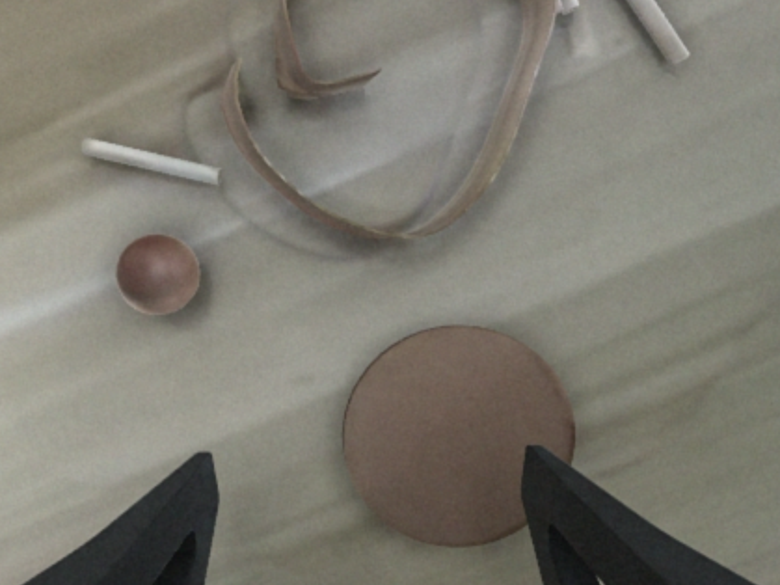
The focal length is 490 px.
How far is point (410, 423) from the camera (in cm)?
15.6
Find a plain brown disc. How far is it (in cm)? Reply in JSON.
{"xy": [436, 472], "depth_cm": 15.9}
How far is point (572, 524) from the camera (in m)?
0.08
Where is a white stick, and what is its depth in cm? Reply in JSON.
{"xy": [138, 159], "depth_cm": 14.2}
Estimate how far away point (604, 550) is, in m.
0.07
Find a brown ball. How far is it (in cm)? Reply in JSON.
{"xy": [151, 259], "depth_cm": 13.4}
